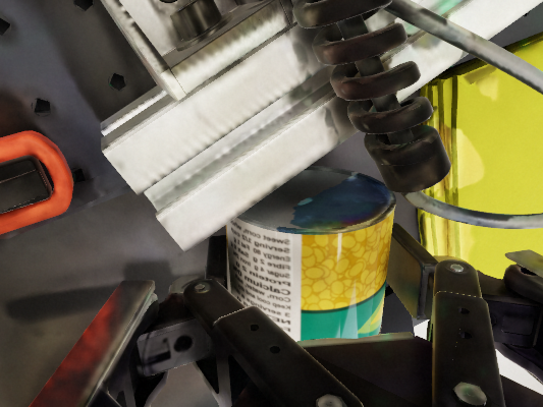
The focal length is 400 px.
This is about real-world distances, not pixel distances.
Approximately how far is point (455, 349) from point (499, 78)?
150mm

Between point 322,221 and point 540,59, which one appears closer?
point 322,221

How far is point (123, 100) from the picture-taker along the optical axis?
13.6 cm

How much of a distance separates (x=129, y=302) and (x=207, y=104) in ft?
0.185

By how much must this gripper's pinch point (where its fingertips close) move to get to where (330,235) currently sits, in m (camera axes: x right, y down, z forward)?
(0.005, -0.006, -0.047)

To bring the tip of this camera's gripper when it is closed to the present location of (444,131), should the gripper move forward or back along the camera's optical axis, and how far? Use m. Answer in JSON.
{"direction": "forward", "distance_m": 0.022}

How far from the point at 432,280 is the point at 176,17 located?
0.363 feet

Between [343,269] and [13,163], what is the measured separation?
10.9 centimetres

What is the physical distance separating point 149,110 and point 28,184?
1.79 inches

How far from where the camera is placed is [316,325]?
13.9 centimetres

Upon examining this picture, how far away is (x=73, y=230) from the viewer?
0.517ft

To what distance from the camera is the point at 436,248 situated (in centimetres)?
23.0

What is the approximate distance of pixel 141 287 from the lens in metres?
0.111

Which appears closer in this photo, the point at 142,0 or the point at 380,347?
the point at 380,347

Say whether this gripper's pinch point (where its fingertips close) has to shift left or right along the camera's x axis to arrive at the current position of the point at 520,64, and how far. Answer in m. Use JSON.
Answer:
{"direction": "right", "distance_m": 0.057}

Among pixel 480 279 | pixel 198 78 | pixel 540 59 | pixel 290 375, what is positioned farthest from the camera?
pixel 540 59

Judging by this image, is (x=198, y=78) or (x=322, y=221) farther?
(x=322, y=221)

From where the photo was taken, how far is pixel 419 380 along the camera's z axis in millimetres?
86

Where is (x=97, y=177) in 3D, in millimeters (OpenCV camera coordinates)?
(-63, -9, 142)

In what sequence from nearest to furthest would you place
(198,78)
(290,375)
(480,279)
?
(290,375)
(198,78)
(480,279)

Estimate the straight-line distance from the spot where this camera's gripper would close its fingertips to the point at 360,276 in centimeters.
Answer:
4.1

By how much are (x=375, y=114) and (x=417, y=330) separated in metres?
1.506

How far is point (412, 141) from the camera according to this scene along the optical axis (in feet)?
0.355

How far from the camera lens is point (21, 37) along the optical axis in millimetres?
119

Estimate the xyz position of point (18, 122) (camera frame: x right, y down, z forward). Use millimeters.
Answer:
(-82, -26, 126)

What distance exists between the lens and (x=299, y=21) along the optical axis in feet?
0.326

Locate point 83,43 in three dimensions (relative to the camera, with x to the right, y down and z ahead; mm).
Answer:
(-60, -51, 125)
